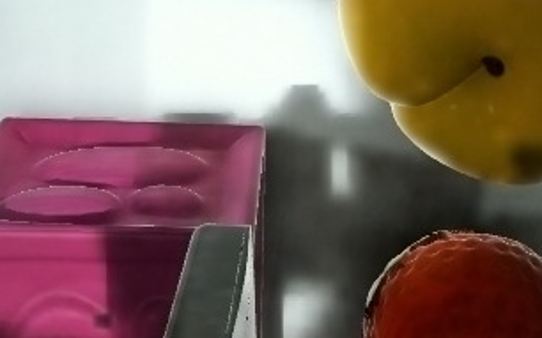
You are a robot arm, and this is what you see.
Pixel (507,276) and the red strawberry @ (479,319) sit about 0.4 inches from each other.
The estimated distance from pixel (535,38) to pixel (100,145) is 3.9 inches.
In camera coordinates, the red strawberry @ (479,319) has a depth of 9.1 inches.
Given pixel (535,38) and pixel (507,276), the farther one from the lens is pixel (507,276).
